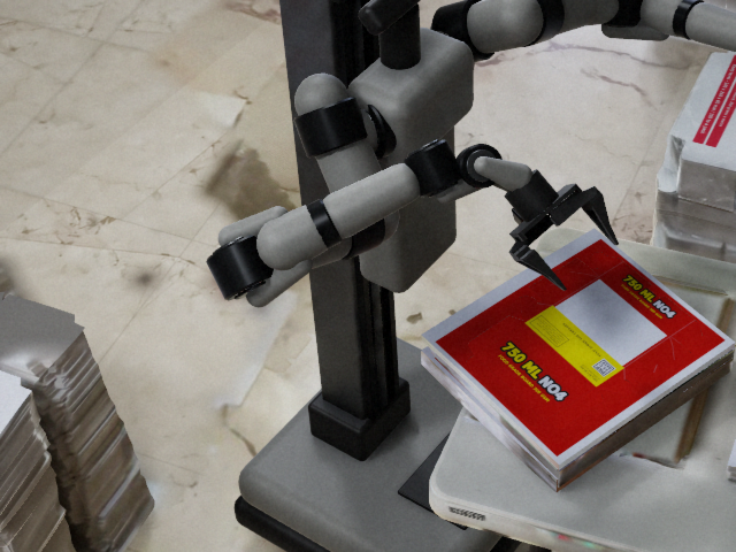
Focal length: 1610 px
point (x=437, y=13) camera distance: 2.47 m.
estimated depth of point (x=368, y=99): 2.32 m.
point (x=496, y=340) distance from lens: 2.36 m.
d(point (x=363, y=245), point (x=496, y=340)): 0.25 m.
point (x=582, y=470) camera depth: 2.27 m.
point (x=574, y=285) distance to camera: 2.43 m.
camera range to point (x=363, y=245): 2.29 m.
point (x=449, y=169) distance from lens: 2.09 m.
